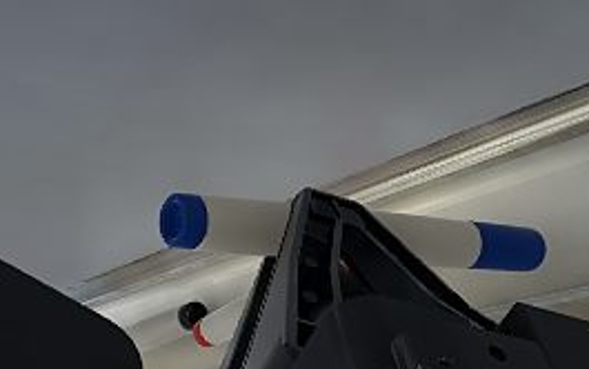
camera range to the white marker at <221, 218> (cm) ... 21
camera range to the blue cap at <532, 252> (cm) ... 26
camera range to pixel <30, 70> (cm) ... 23
